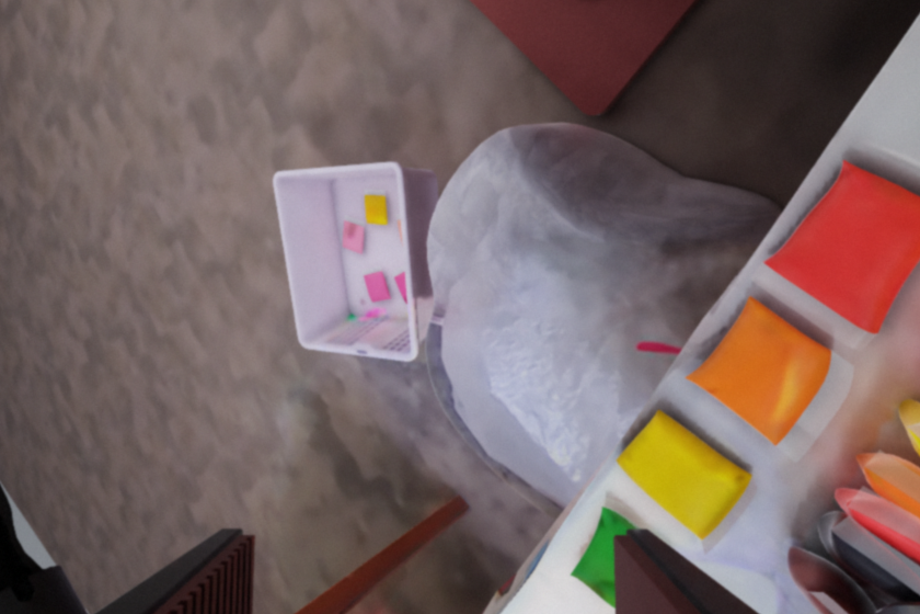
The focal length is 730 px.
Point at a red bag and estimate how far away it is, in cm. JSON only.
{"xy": [853, 256], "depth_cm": 33.0}
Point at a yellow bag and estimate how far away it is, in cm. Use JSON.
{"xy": [655, 463], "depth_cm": 41.1}
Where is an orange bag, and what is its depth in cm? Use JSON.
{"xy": [777, 370], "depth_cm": 36.0}
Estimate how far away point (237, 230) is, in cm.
185.7
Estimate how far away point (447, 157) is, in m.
1.421
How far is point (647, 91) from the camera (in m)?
1.162
